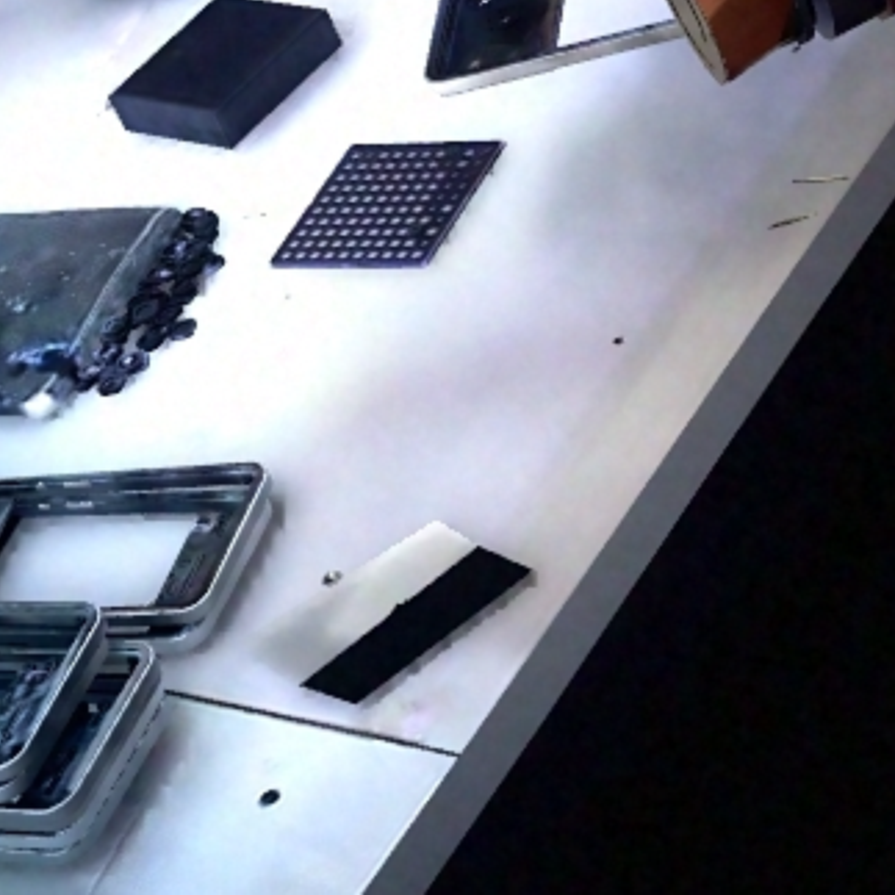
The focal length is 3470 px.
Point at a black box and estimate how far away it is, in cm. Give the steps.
Position in the image: (203, 62)
Edges: (156, 135), (296, 5)
Size in pixels = √((296 - 156)² + (135 - 5)²) = 191 px
True size ≈ 8.7 cm
Depth = focal length × true size / size in pixels = 3470 × 8.7 / 191 = 158.1 cm
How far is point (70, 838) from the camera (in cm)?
119.5
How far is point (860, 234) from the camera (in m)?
1.361
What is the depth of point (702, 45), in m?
1.164
